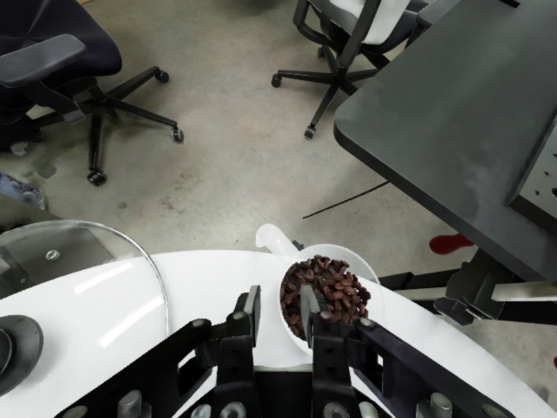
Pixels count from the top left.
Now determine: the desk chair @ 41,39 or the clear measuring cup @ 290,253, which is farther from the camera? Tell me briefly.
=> That's the desk chair.
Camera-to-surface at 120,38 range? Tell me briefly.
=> That's 137.5 centimetres.
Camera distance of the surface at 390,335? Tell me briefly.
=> Looks like 9.7 centimetres.
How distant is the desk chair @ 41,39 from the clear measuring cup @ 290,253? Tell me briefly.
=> Roughly 116.0 centimetres in a straight line.
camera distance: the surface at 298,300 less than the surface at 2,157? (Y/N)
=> Y
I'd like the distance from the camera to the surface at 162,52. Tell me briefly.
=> It's 135.9 centimetres away.
